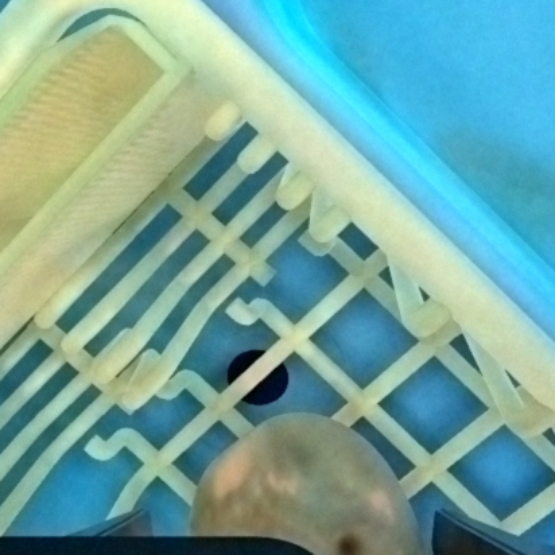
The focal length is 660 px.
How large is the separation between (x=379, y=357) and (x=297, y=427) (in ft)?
0.107

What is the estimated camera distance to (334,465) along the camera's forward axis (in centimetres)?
15.1

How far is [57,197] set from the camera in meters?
0.107

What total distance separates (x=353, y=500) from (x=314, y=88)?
0.300 ft

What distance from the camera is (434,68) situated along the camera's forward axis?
0.154 m

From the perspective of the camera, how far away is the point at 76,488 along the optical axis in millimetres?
187

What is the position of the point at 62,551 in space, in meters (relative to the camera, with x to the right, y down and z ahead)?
(-0.013, 0.016, 0.041)

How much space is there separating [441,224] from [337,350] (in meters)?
0.074

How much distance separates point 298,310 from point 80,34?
0.315 ft

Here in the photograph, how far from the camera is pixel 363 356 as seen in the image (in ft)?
0.575

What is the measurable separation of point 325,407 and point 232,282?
52 millimetres

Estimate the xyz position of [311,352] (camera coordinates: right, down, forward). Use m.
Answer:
(0.008, 0.018, 0.167)

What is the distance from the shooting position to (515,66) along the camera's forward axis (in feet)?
0.499

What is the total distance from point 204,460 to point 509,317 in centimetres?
11.3

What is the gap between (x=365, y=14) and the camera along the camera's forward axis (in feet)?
0.499

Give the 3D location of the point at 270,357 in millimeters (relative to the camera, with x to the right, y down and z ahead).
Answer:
(-2, 20, 168)

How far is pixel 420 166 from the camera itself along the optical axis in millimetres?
119

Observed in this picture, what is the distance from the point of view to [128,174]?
0.389 feet
